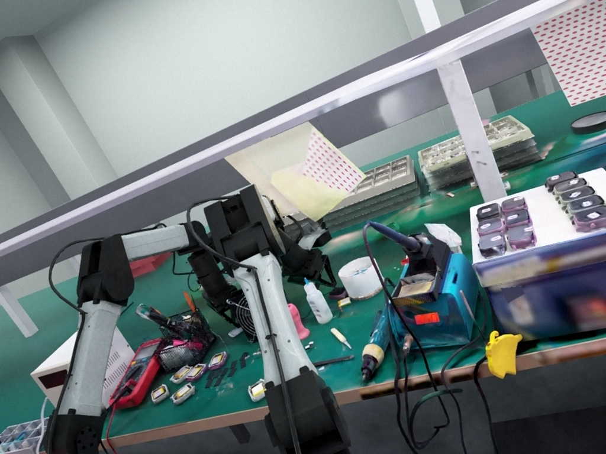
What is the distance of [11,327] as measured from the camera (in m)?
2.356

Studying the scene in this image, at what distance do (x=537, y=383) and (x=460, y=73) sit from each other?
3.983 feet

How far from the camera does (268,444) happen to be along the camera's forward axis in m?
1.903

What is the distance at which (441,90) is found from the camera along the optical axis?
1.257 m

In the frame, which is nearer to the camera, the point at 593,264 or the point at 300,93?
the point at 593,264

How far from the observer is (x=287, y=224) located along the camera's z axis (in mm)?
1591

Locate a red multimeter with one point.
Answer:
(134, 379)

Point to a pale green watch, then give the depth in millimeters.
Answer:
[565,200], 702 millimeters

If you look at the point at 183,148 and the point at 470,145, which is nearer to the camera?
the point at 470,145

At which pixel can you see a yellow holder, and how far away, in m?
(497, 362), 0.667 m

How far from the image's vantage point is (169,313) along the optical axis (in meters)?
1.523

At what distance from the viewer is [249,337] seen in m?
1.085

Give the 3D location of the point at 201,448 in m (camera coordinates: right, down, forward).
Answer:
(-0.443, 0.969, 2.070)

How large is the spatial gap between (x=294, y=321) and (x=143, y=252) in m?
0.341

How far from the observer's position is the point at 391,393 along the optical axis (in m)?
0.774

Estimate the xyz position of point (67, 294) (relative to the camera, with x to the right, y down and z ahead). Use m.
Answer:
(-1.226, 0.353, 2.474)

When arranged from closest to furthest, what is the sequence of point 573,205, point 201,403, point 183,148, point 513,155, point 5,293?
point 573,205, point 201,403, point 513,155, point 183,148, point 5,293

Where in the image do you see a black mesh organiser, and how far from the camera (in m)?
(176, 362), 1.125 m

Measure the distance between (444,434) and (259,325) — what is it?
1205mm

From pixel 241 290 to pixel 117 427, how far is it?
39.1cm

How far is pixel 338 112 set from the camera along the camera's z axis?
1.342 m
